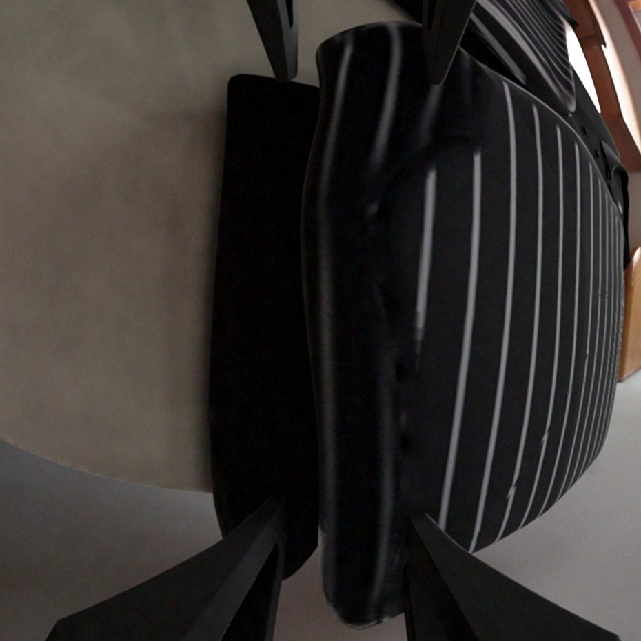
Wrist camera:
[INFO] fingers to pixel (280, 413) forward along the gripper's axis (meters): 0.012
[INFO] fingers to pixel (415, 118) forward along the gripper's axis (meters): 0.006
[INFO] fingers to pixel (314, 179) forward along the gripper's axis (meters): 0.010
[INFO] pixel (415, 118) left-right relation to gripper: right
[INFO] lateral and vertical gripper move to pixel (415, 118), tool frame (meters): right by 0.019, up by 0.108
